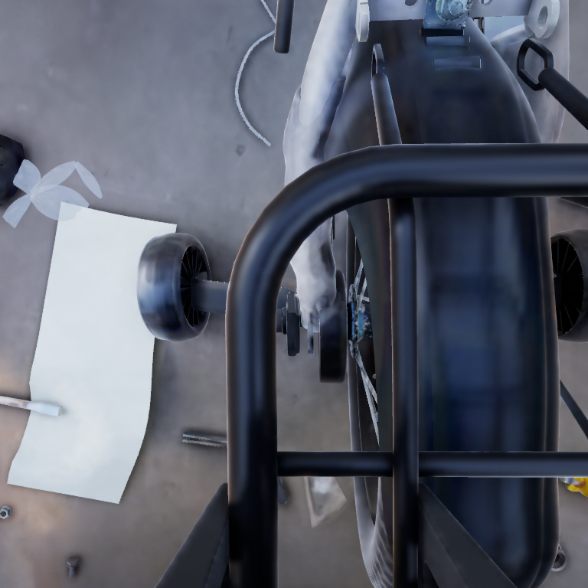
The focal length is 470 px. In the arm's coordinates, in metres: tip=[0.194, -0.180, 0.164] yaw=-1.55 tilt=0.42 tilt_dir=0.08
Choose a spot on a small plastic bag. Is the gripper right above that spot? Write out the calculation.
Small plastic bag: pixel (331, 495)
Where the gripper would land: (312, 347)
Error right in the image ~ 0.023 m
Error up in the image ~ -0.191 m
Image right, in the arm's axes = (cos(yaw), sin(yaw)) = (cos(-1.55), sin(-1.55)) = (0.021, -1.000)
Image up, in the arm's axes = (-sin(yaw), cos(yaw)) = (1.000, 0.021)
Move = error right * image right + error up * image up = 0.023 * (0.021, -1.000) + (-0.191) * (1.000, 0.021) = (-0.191, -0.027) m
Target = tip + move = (0.194, -0.180) + (-0.191, -0.027) = (0.003, -0.207) m
Length of the move = sqrt((-0.191)**2 + (-0.027)**2) = 0.193 m
Lined up (within 0.02 m)? 0.193 >= 0.02, so no
